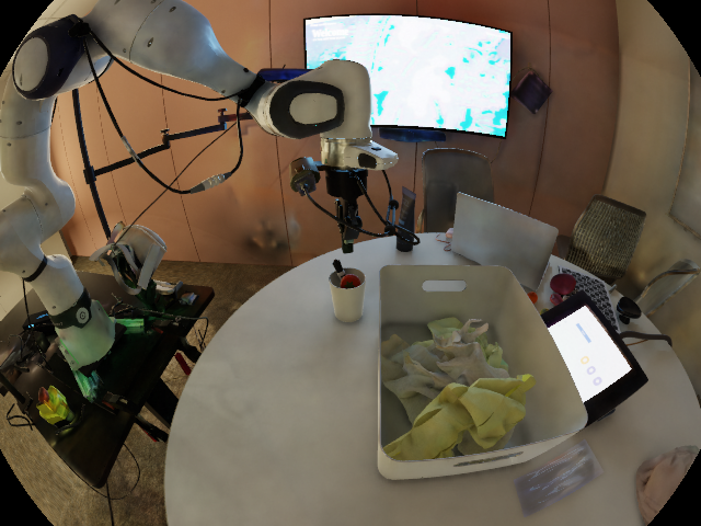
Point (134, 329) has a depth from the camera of 52.6 centimeters.
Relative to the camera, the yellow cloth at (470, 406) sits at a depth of 29.6 centimeters.
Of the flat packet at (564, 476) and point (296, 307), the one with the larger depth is point (296, 307).
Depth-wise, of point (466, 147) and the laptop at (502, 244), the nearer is the laptop at (502, 244).
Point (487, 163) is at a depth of 123.6 centimeters.
